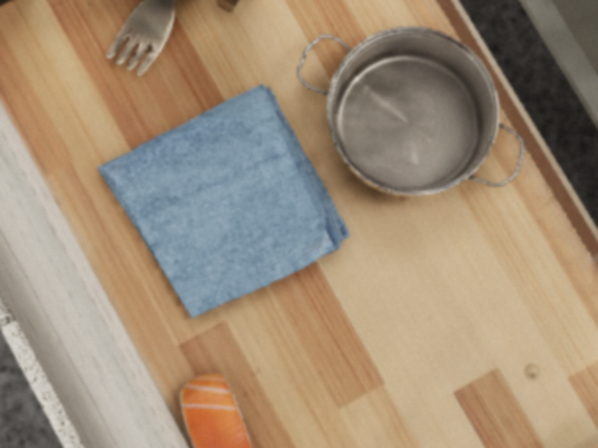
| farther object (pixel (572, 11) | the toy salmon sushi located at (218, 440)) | pixel (572, 11) |
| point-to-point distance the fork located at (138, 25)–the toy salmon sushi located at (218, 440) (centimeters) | 24.5 |
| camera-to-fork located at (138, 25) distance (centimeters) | 70.8 |
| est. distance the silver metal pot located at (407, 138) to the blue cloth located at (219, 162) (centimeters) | 11.0 |
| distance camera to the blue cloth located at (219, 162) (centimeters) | 69.2 |
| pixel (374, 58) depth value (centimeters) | 70.8 |
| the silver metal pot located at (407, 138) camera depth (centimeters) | 70.2 |
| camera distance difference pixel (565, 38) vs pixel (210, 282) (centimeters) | 39.6 |
